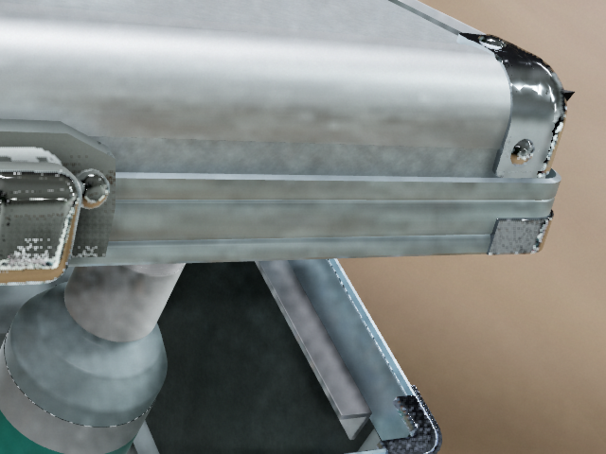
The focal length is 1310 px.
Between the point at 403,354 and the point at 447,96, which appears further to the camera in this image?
the point at 403,354

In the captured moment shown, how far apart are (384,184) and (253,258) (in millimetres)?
29

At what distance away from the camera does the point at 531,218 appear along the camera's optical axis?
268mm

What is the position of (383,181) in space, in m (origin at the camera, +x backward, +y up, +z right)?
(-0.242, 0.008, 0.015)

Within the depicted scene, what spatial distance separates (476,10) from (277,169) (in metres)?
0.568

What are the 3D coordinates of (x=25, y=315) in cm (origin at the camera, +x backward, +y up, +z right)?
(-33.2, -2.2, -7.0)

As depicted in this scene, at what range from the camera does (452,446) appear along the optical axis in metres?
0.493

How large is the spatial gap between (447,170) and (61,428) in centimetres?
13.1

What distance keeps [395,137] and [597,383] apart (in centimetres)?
34.7

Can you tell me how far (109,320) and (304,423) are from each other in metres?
0.063

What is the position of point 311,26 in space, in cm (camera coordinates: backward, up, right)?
(-24.9, 3.8, 0.2)

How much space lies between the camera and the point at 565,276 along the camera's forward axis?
61.0 cm

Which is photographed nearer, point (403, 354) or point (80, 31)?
point (80, 31)

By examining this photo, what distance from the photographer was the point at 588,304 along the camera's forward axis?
601 millimetres

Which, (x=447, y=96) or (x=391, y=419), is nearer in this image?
(x=447, y=96)

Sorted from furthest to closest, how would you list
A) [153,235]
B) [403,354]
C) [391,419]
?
[403,354]
[391,419]
[153,235]

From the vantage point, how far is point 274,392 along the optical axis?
357 millimetres

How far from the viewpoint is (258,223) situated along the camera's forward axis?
0.756 ft

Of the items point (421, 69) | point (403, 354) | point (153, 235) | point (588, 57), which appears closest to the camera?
point (153, 235)

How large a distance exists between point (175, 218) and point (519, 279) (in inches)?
15.41

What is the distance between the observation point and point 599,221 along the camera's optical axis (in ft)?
2.161

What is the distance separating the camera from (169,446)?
40.4cm

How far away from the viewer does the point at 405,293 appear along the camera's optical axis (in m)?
0.549
